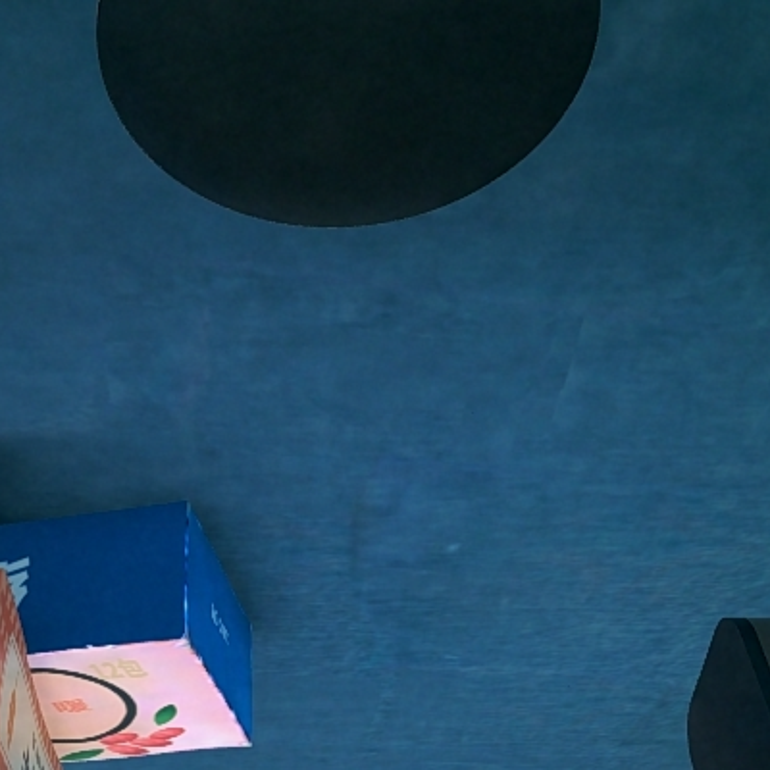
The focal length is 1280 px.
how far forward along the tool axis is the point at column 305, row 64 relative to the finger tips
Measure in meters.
~0.064 metres
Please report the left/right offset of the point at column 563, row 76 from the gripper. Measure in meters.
0.036 metres right
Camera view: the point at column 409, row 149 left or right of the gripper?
right
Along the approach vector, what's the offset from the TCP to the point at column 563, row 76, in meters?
~0.065 metres
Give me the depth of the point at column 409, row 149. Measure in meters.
~0.179 metres
